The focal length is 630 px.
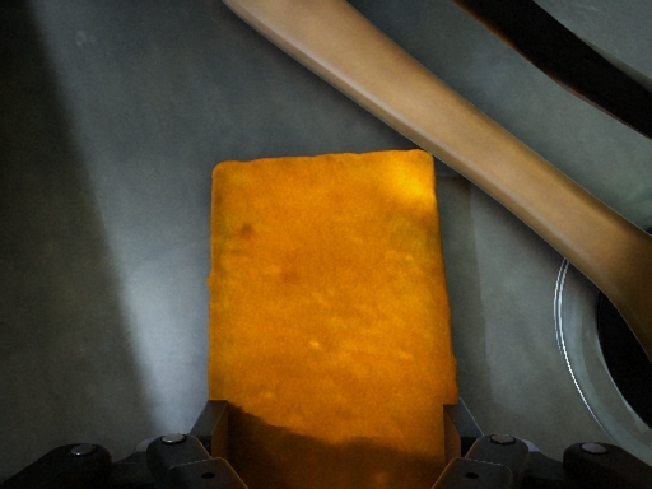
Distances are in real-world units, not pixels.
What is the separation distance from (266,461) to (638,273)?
13.3cm

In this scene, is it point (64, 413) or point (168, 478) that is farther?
point (64, 413)

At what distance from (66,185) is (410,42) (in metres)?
0.142

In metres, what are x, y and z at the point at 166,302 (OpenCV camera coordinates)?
(-0.053, 0.019, 0.211)

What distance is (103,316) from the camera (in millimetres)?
209

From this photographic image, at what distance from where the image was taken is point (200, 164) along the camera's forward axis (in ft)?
0.760

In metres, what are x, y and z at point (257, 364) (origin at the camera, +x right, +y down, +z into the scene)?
(-0.020, 0.034, 0.182)

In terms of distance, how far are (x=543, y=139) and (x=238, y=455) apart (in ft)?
0.515

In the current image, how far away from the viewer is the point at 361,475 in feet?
0.561

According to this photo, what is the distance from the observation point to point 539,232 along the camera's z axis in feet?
0.718

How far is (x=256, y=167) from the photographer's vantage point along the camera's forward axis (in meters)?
0.202

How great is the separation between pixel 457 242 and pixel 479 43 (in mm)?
86

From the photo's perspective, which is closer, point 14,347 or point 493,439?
point 493,439

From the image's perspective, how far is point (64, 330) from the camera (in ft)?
0.678

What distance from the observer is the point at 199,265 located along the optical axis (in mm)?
217

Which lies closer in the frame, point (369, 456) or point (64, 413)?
point (369, 456)

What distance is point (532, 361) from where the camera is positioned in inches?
8.17

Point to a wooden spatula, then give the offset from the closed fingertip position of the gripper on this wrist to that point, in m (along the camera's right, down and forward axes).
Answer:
(399,84), offset (0.024, -0.113, 0.041)
